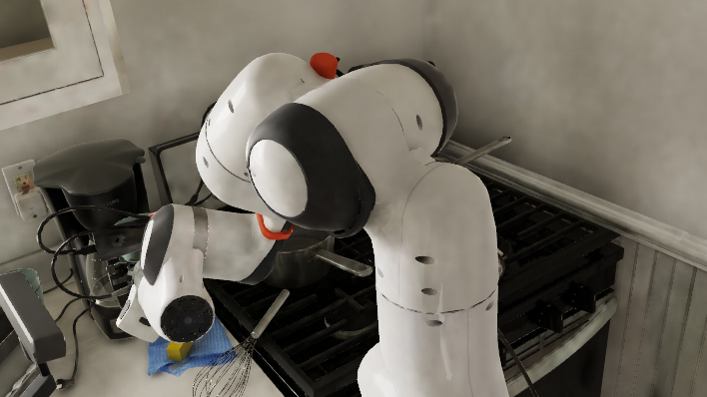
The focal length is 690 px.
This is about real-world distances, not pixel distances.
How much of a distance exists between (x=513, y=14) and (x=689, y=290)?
714mm

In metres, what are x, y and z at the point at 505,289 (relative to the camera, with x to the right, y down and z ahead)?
(0.282, 0.170, 1.297)

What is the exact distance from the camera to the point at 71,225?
1.295 metres

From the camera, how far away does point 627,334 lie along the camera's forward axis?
1637 millimetres

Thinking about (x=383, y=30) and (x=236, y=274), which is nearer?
(x=236, y=274)

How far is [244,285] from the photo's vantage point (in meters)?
1.487

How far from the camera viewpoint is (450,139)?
1.963 metres

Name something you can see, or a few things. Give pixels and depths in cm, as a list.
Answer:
- grate (326, 383): 110.6 cm
- silver whisk (258, 333): 120.8 cm

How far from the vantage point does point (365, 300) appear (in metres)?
1.352

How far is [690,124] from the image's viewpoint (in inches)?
53.18

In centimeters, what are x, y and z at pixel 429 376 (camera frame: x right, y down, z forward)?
(6.8, 15.9, 61.6)

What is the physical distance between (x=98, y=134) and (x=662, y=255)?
122.5cm

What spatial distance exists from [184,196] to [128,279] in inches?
15.93

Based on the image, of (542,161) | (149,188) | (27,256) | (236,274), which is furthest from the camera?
(542,161)

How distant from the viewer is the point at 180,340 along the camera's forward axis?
2.868 ft

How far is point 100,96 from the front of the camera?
1094 millimetres

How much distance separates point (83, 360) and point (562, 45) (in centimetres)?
118.8

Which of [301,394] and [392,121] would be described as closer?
[392,121]
